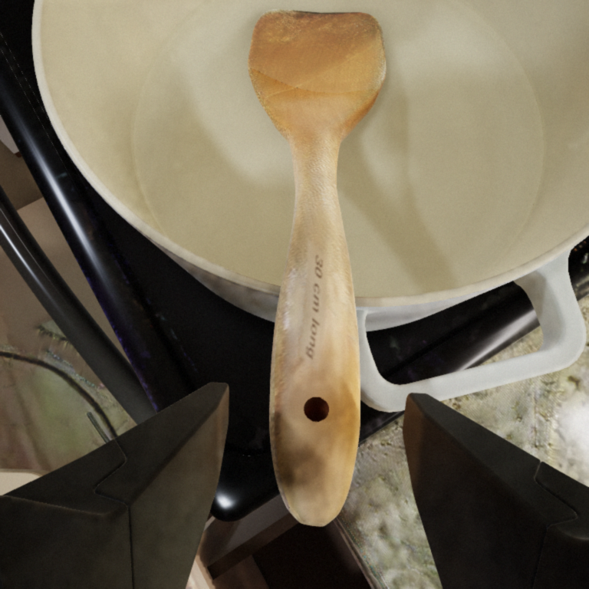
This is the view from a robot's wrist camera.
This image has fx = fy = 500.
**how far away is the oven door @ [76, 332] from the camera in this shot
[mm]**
Around 339 mm.

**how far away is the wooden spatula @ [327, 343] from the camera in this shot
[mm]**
Around 125 mm.

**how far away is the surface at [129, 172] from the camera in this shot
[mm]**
Around 246 mm.

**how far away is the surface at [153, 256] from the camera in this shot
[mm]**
Around 290 mm.

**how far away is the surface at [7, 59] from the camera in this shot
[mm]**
Around 319 mm.

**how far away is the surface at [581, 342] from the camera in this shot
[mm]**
Around 161 mm.

